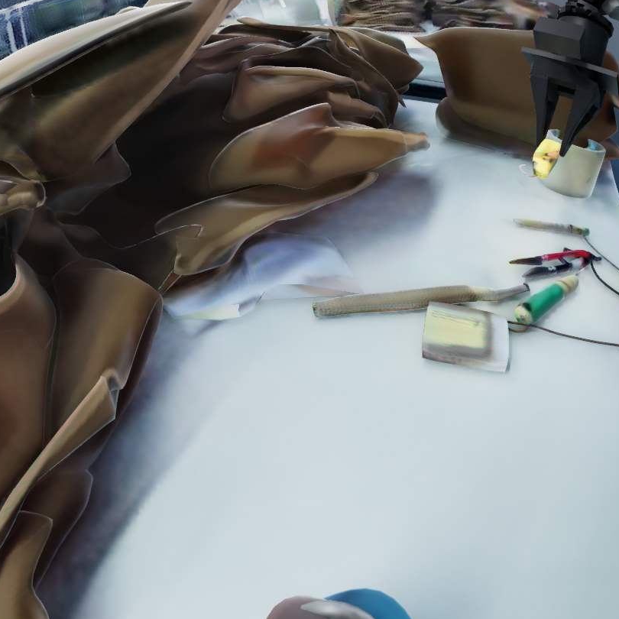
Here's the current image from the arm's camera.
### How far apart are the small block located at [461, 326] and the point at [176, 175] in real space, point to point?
0.313 meters.

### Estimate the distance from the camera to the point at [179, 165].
0.406 meters.

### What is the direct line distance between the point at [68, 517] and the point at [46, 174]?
0.249 meters.

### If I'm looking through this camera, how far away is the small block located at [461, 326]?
0.317 meters.

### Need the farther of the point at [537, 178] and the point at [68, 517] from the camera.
The point at [537, 178].

